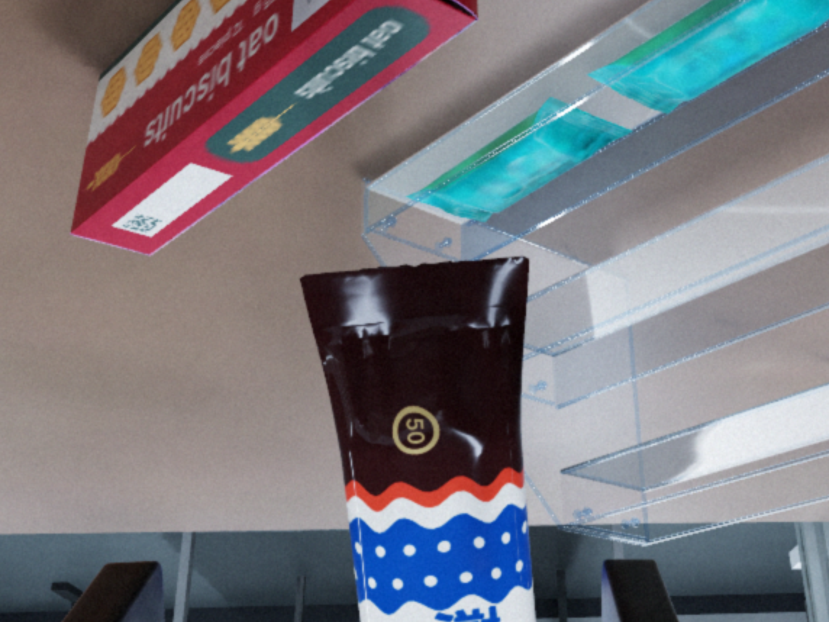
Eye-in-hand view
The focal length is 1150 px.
For alignment with the point at (150, 21), how should the TCP move sideways and vertically in the tool frame? No need to be exact.
Answer: 14cm to the left and 9cm up, roughly.
Can you tell me the distance from the gripper's fingers to the snack bar at (455, 353)? No need to be exact.
Answer: Something like 5cm.
Distance of the point at (150, 21) from the lens? No need to be exact.
Answer: It's roughly 53cm from the lens.
